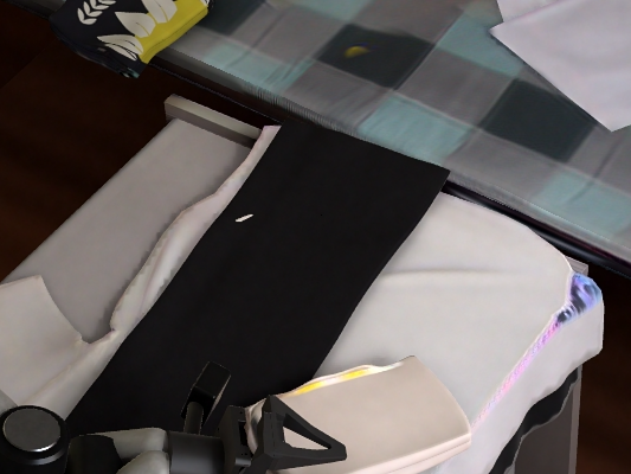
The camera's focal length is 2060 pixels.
> depth from camera for the spot at <351, 261>
In centimeters, please. Answer in a sentence.
It's 200 cm away.
> Camera distance of the spot at <502, 197>, in centimeters? Tell me briefly.
Estimated at 223 cm.
> Tell me how far into the scene the spot at <482, 12> sits, measured from the camera. In centimeters, please. Answer in a sentence.
I'd say 243 cm.
